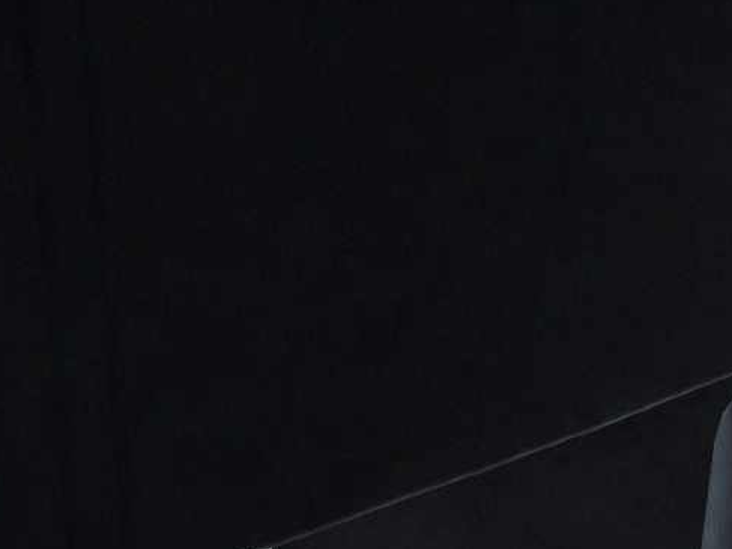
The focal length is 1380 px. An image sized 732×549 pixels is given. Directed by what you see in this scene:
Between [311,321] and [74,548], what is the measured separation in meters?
0.030

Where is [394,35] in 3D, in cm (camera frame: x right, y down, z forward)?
(0.3, -2.2, 12.8)

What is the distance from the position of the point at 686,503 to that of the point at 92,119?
0.446 ft

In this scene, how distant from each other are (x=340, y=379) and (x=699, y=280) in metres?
0.057

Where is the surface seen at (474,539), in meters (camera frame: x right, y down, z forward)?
(0.017, 0.040, 0.210)

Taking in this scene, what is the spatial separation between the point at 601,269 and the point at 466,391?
24 millimetres

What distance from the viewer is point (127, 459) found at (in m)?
0.114

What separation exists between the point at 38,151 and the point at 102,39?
1.0cm

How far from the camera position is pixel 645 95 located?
0.508 feet

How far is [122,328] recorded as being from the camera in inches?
4.42

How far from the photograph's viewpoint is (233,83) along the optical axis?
0.382ft

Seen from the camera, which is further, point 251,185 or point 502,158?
point 502,158

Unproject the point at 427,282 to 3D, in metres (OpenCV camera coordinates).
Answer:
(0.006, 0.001, 0.136)

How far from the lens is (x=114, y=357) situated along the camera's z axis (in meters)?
0.112

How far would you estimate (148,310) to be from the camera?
11.4cm

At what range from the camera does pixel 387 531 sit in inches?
8.18

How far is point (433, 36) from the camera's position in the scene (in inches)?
5.18

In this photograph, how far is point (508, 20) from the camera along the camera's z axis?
0.454ft
